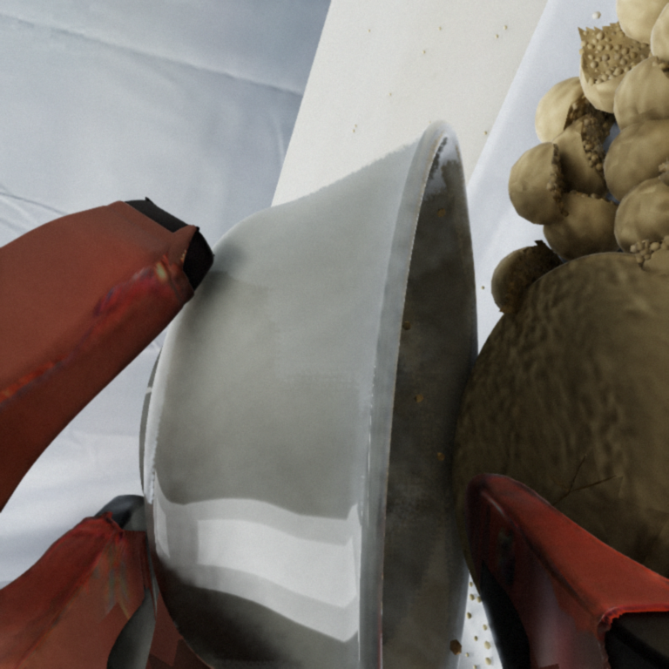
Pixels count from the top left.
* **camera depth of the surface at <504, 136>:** 20 centimetres
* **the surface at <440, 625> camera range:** 16 centimetres
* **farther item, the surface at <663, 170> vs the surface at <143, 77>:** The surface at <143, 77>
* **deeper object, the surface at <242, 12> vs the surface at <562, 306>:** The surface at <242, 12>
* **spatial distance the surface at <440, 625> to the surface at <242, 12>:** 50 centimetres
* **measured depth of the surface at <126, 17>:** 49 centimetres
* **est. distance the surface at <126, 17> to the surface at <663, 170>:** 48 centimetres
